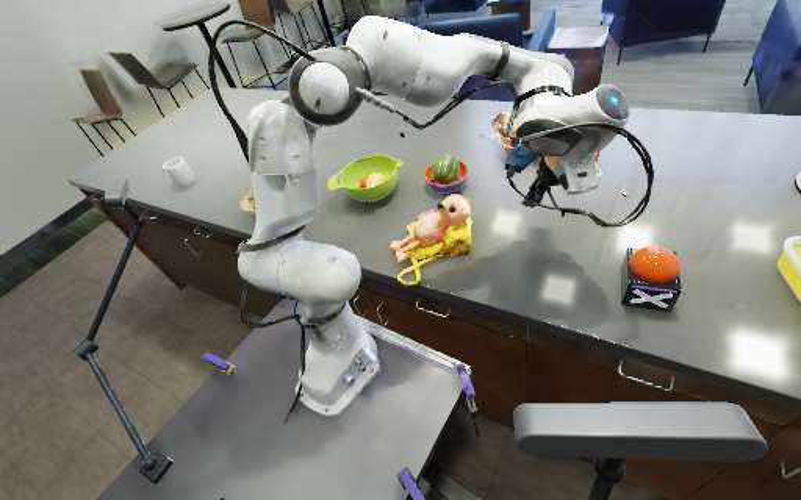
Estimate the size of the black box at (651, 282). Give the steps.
Real size ≈ 13.4 cm
Endpoints: (651, 245), (651, 308)
Size in the image = 308 - 245 = 63 px
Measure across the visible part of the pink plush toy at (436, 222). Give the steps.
Real size ≈ 23.9 cm
Endpoints: (396, 257), (465, 198)
Size in the image = sqrt((465 - 396)^2 + (257 - 198)^2) = 91 px
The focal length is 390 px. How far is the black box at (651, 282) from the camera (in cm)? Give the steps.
Depth = focal length * real size / size in the image = 390 * 13.4 / 63 = 83.0 cm
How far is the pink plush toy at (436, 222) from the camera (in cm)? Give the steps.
Depth = focal length * real size / size in the image = 390 * 23.9 / 91 = 102.4 cm
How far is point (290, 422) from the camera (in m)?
0.88
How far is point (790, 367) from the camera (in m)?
0.69
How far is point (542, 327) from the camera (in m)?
0.86
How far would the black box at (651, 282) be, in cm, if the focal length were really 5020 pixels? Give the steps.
Depth = focal length * real size / size in the image = 5020 * 13.4 / 63 = 1067.7 cm
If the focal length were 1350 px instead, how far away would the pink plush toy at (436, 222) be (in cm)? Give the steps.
Depth = focal length * real size / size in the image = 1350 * 23.9 / 91 = 354.6 cm
